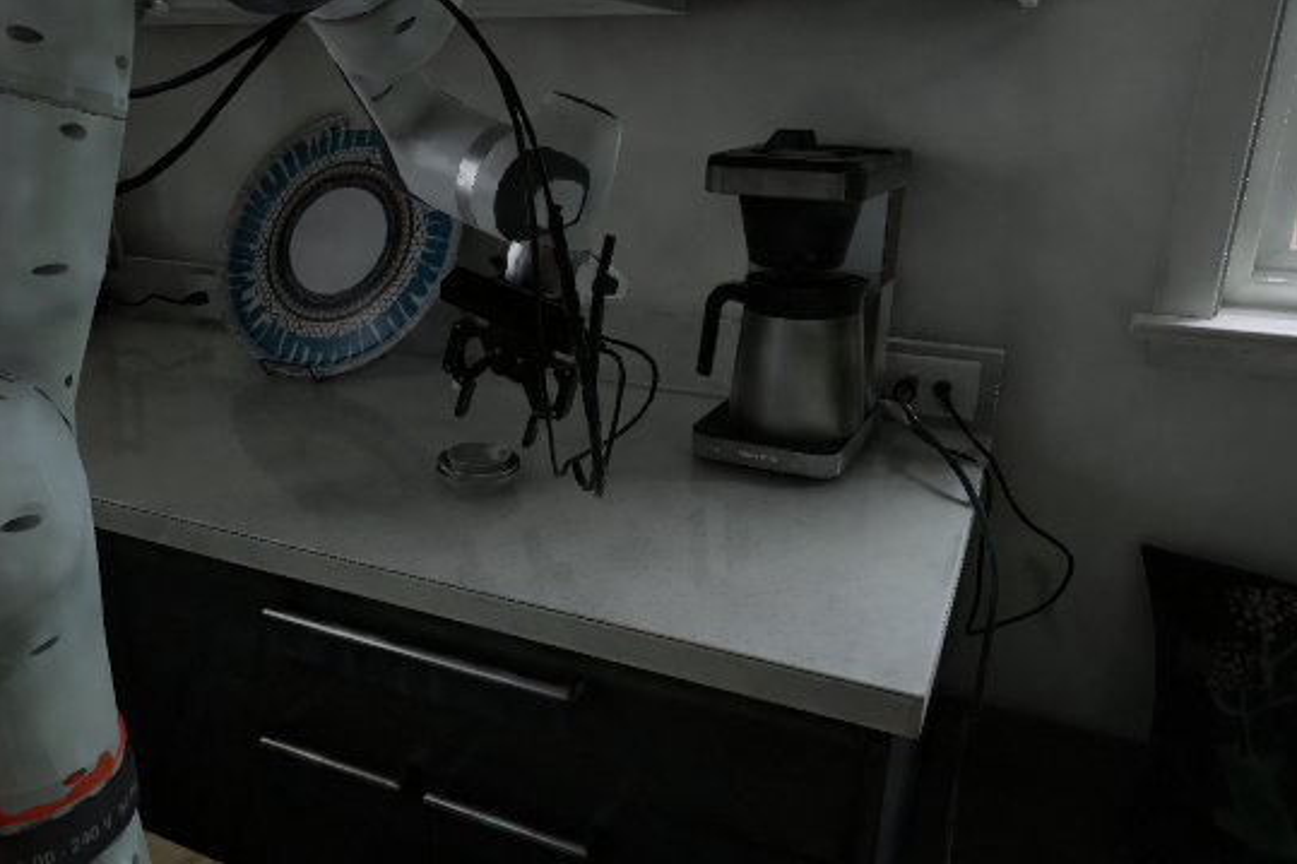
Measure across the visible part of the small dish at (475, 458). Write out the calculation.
Real span ≈ 6.7 cm
Opposite edges: (448, 458), (510, 458)
Apparent span = 510 - 448 = 62 px
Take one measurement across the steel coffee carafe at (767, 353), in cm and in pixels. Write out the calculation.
Real span ≈ 18.2 cm
Opposite edges: (700, 350), (863, 359)
Apparent span = sqrt((863 - 700)^2 + (359 - 350)^2) = 163 px
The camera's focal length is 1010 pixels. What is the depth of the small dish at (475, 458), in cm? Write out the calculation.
Depth = focal length * real span / apparent span = 1010 * 6.7 / 62 = 109.1 cm
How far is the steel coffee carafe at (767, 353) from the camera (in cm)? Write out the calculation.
Depth = focal length * real span / apparent span = 1010 * 18.2 / 163 = 112.8 cm
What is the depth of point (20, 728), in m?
0.53
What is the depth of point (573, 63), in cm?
137.5
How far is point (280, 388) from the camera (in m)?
1.43
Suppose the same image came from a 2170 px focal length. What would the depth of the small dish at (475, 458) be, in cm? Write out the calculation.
Depth = focal length * real span / apparent span = 2170 * 6.7 / 62 = 234.5 cm
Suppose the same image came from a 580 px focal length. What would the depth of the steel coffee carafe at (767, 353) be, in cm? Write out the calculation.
Depth = focal length * real span / apparent span = 580 * 18.2 / 163 = 64.8 cm
